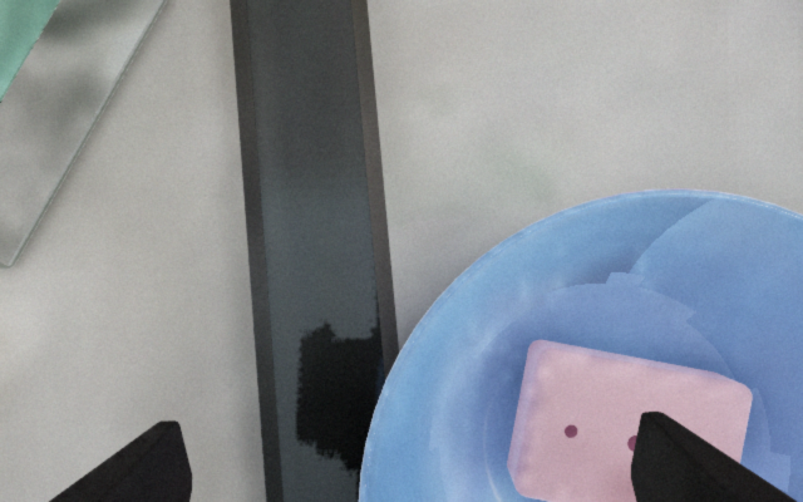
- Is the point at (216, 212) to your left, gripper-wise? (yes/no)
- yes
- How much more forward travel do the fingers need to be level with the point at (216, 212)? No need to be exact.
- 12 centimetres
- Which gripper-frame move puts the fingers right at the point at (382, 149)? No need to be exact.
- left by 1 centimetre, up by 0 centimetres and forward by 13 centimetres
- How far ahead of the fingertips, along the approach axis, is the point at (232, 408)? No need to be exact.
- 9 centimetres
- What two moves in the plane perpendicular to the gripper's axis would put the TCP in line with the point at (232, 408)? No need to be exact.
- left by 6 centimetres and down by 7 centimetres
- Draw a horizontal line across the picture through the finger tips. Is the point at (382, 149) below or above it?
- above
